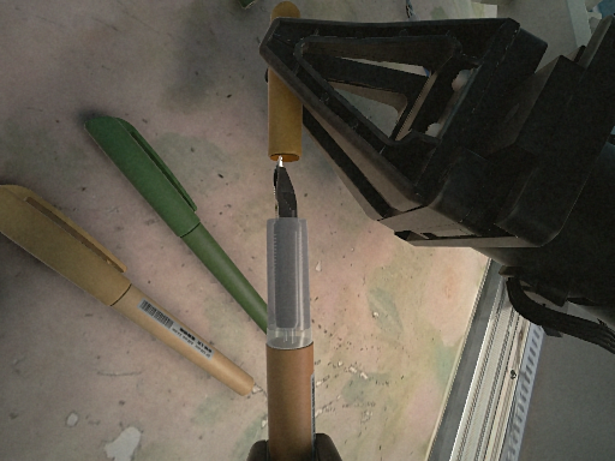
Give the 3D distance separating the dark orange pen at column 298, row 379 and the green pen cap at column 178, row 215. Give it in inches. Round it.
4 inches.
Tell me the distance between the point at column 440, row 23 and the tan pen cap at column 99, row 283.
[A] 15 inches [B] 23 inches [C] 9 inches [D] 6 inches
D
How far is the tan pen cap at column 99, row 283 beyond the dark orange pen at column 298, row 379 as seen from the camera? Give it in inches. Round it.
2 inches.
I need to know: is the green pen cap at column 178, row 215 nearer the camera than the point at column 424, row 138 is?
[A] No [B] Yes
A
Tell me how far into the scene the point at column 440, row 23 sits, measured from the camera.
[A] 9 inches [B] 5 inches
B
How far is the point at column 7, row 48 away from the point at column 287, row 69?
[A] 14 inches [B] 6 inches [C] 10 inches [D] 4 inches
D
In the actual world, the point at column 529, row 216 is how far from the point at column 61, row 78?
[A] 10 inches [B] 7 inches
B
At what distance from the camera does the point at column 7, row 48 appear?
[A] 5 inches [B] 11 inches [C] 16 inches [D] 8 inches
A
